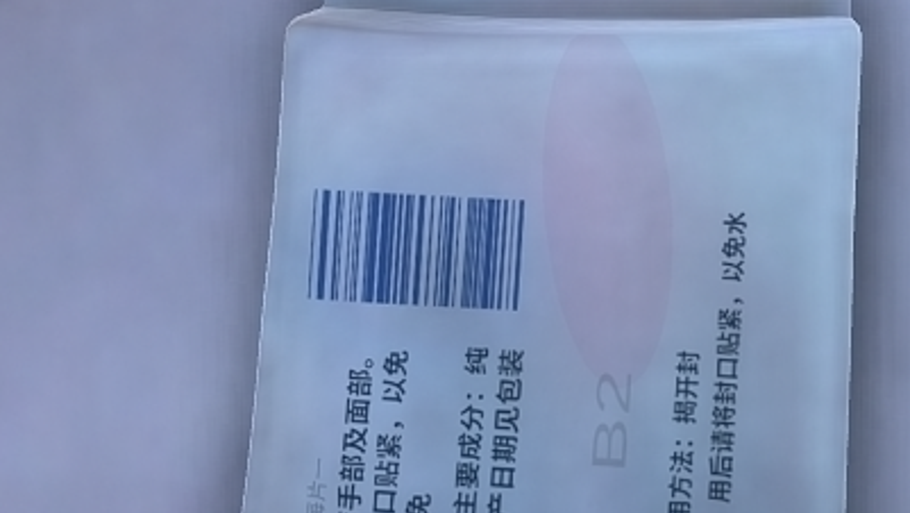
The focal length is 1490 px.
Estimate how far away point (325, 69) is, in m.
0.11
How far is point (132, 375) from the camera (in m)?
0.13
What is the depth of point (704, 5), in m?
0.12
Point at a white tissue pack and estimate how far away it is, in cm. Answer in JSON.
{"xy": [582, 443], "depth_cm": 10.3}
